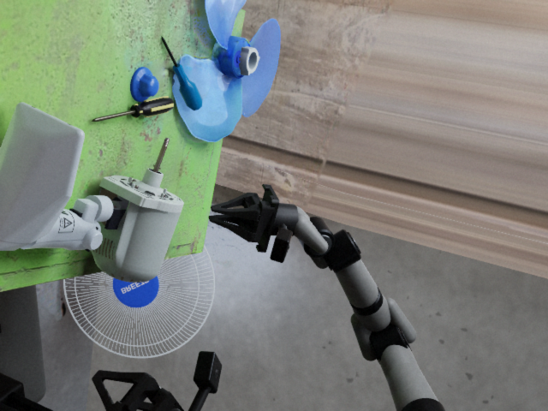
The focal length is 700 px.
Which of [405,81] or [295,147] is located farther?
[295,147]

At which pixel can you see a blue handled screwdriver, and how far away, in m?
[187, 89], 1.190 m

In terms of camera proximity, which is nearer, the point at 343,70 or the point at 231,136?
the point at 343,70

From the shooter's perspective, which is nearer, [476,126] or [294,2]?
[476,126]

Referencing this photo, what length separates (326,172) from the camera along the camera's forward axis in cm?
173.8

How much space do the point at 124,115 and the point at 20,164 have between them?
0.888ft

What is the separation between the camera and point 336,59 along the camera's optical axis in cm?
166.5

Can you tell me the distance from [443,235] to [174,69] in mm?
792

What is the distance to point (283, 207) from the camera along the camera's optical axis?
1.177 meters

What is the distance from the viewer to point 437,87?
157.2 cm

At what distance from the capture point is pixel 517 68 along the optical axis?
1.488 m

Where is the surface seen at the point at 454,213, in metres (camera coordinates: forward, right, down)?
(1.614, 0.418, 0.019)

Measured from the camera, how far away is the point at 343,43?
5.411 ft

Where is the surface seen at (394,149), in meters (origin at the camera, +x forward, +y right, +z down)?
(1.647, 0.285, -0.133)

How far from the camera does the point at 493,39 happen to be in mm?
1498

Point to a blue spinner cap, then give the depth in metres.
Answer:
(139, 81), 1.093 metres

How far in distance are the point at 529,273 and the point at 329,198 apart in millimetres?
503

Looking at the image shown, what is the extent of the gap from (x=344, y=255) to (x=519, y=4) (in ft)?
2.237

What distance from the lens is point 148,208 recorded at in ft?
3.435
